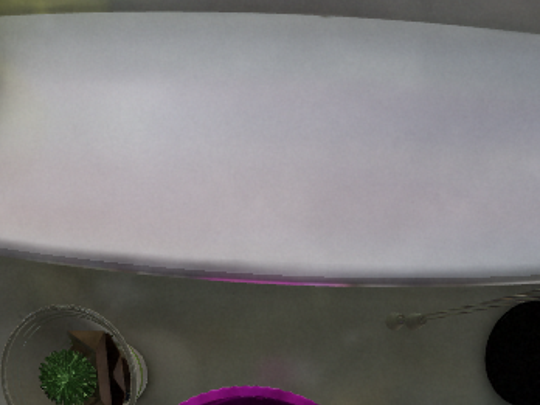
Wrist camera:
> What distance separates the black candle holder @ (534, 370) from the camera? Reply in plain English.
About 0.368 metres.
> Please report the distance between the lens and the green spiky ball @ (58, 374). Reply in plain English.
0.294 metres.
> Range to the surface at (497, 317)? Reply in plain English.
Maybe 0.405 metres.
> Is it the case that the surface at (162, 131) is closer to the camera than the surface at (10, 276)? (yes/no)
Yes.
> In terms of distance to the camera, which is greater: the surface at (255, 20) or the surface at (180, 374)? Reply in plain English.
Farther: the surface at (180, 374)
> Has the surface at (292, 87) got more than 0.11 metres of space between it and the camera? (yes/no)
Yes.
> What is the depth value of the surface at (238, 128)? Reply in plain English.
I'd estimate 0.147 metres.
